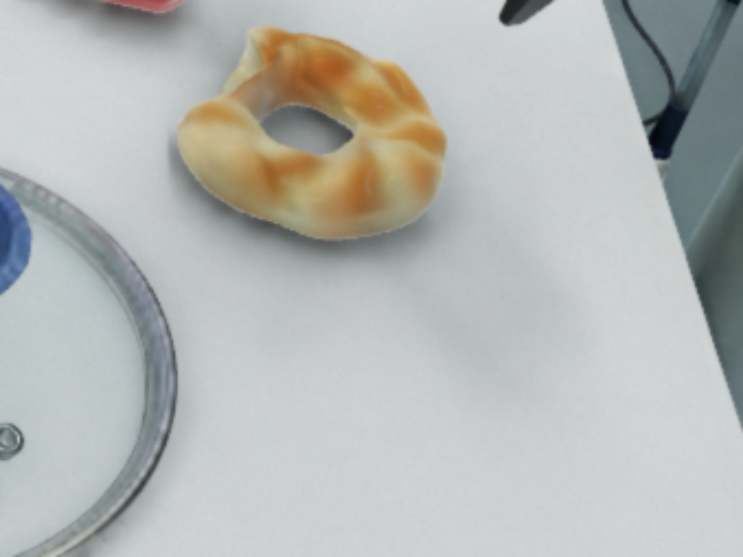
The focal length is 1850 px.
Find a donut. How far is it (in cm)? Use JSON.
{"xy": [340, 80], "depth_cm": 68.4}
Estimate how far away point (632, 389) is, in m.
0.64
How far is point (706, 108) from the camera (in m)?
2.10
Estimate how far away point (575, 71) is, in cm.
77.2
